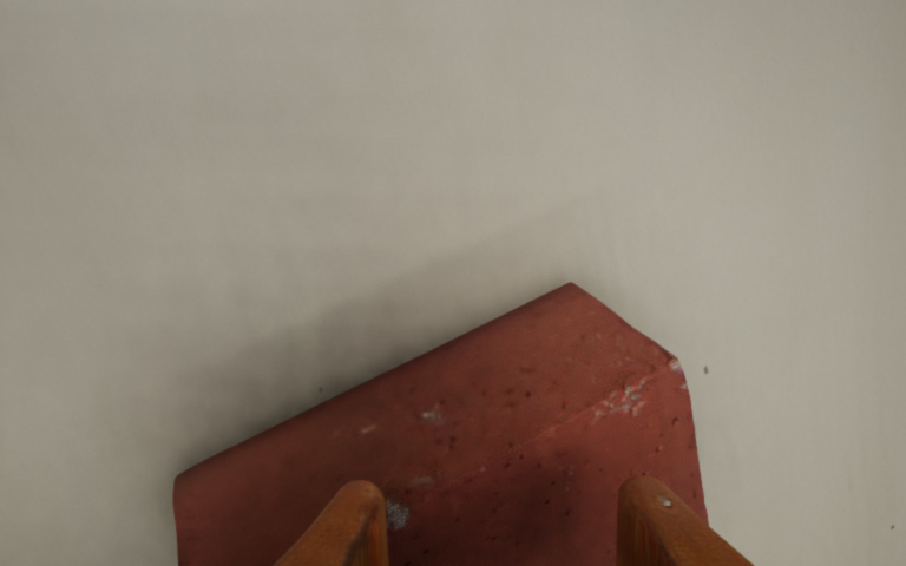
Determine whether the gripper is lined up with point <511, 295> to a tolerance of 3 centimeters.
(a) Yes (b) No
a

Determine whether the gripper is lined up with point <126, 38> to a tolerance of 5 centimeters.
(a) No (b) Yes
a

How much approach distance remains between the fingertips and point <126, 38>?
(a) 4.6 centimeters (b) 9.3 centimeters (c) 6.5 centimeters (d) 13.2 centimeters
a

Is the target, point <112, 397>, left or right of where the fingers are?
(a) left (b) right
a

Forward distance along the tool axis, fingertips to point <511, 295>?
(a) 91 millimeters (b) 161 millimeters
a

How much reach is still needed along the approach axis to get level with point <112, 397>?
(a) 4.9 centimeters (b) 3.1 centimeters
a

